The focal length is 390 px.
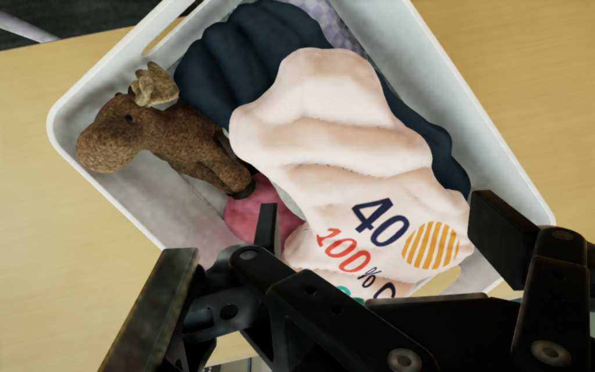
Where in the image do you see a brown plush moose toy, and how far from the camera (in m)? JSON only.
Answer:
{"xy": [104, 153], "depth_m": 0.295}

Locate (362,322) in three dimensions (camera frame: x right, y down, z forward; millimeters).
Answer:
(13, 27, 78)

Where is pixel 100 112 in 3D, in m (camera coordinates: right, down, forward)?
(-0.163, -0.061, 0.323)

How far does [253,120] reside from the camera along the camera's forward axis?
12.30 inches

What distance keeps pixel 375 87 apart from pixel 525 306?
0.815 ft

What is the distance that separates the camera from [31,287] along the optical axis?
50.4 cm

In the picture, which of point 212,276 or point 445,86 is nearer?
point 212,276

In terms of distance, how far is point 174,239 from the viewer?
0.361 meters

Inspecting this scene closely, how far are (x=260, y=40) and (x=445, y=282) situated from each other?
415 millimetres

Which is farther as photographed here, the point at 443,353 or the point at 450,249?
the point at 450,249

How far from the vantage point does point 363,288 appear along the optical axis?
15.47 inches

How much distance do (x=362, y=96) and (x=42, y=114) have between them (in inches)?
15.00

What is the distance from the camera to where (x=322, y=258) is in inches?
14.78

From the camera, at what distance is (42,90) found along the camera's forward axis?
0.448 meters

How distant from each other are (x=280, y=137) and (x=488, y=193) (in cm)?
18.9

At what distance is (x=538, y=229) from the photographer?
122 millimetres

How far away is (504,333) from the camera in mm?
82

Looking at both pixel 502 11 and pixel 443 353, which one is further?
pixel 502 11
